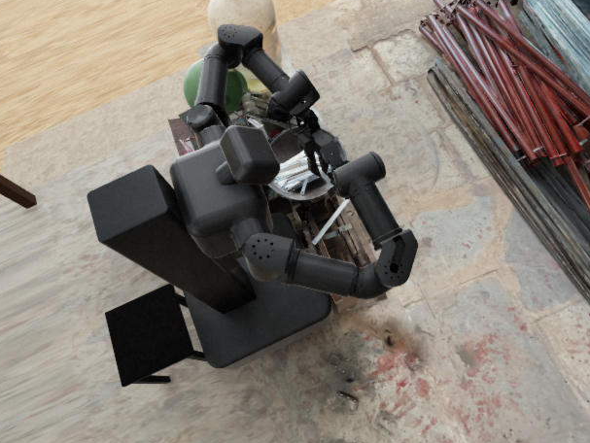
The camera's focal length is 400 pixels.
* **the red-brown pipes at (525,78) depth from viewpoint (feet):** 7
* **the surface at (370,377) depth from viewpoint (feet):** 7
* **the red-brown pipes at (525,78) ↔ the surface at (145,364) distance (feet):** 8
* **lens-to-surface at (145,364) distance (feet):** 6
